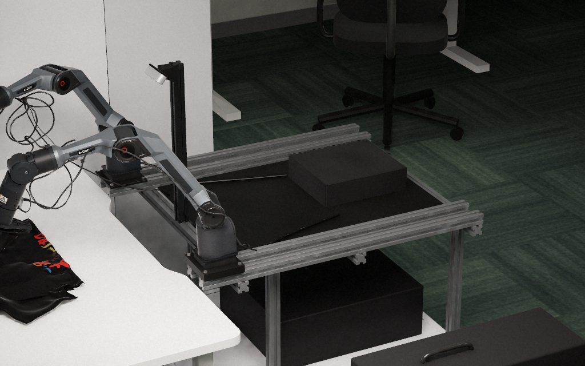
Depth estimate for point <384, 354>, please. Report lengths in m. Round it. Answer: Approximately 3.8 metres
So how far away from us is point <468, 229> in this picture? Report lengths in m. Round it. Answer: Approximately 4.3 metres
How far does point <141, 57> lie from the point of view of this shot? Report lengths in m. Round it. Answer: Approximately 4.8 metres
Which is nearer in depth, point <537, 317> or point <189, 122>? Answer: Point <537, 317>
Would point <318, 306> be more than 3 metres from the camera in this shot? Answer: Yep
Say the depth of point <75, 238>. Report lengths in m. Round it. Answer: Approximately 4.2 metres
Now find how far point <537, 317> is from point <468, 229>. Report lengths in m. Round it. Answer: Approximately 0.4 metres
